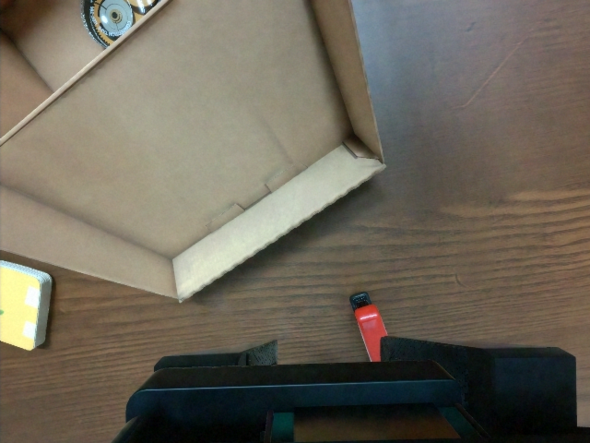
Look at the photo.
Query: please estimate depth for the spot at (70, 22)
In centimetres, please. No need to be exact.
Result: Around 20 cm.
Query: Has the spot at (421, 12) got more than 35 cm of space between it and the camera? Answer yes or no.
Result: No
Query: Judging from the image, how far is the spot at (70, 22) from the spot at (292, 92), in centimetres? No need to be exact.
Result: That's roughly 19 cm.
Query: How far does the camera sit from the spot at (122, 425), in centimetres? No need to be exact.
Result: 29 cm.
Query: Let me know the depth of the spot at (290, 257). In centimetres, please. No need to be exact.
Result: I'd estimate 24 cm.
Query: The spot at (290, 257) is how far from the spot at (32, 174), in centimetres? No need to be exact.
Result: I'd say 18 cm.
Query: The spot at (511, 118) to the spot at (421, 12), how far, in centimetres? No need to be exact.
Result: 11 cm
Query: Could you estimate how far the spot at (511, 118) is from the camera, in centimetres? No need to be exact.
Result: That's 21 cm.
